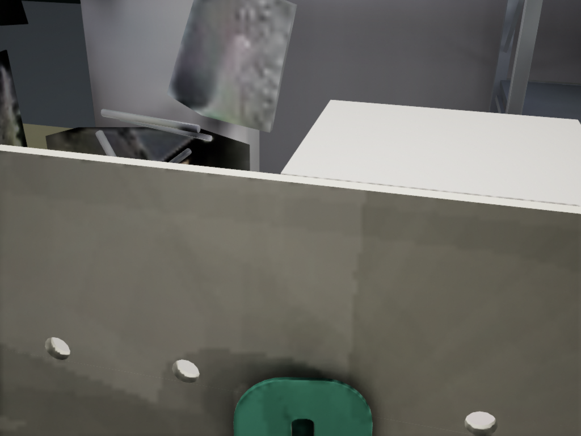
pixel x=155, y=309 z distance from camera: 10.8 cm.
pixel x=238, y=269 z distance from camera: 10.0 cm.
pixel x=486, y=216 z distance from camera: 8.7 cm.
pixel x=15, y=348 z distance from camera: 12.0 cm.
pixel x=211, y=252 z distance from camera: 10.0 cm.
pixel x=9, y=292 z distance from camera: 11.4 cm.
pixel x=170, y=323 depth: 10.8 cm.
